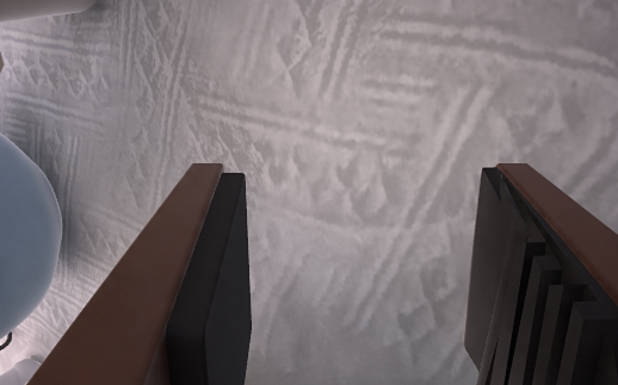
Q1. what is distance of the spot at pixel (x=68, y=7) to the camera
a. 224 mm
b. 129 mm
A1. a.

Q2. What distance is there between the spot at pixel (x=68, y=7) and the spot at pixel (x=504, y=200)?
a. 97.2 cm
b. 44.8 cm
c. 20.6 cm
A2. c.

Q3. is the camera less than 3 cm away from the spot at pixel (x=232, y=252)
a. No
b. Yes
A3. a.

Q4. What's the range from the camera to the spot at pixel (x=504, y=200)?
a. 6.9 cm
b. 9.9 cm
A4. a.

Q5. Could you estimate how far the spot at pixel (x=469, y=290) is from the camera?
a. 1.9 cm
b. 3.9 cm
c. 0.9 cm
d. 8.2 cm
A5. d.

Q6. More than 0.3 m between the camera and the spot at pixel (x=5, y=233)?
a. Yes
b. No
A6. b.

